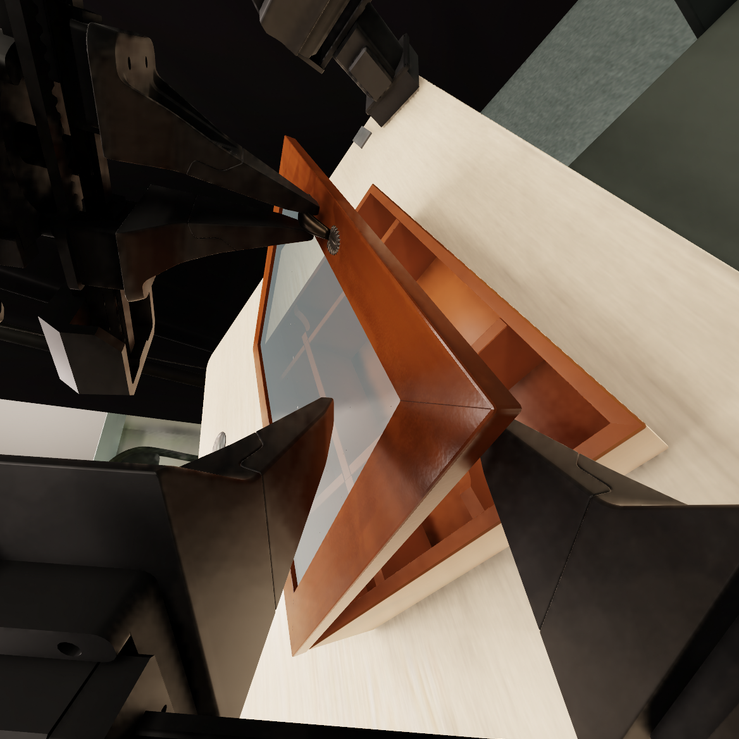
the point at 31,68 depth (from camera) = 9.1 cm
the point at 503,642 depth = 15.0 cm
measured depth of the point at 657,681 = 4.3 cm
distance the point at 367,509 to the point at 503,642 = 11.9 cm
more distant: the point at 383,310 or the point at 150,252 = The point at 150,252
est. distance the point at 150,252 to the point at 475,602 = 21.7 cm
the point at 475,602 vs the point at 367,509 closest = The point at 367,509
line length the point at 31,68 to the point at 657,681 = 18.6 cm
